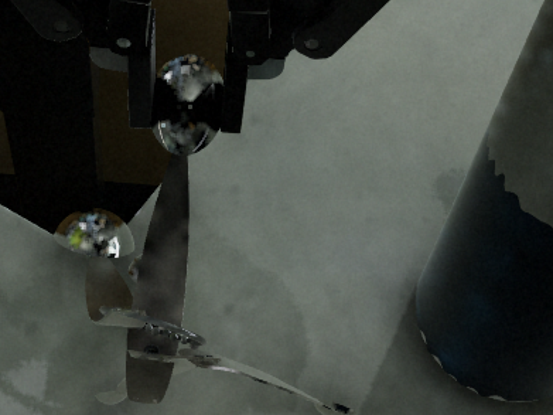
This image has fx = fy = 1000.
the spot at pixel (290, 346) z distance from camera = 0.38 m
the spot at pixel (429, 350) camera distance = 0.38 m
the spot at pixel (137, 80) depth estimate = 0.32 m
the spot at pixel (378, 353) distance from lens = 0.39 m
the spot at pixel (7, 356) camera range = 0.37 m
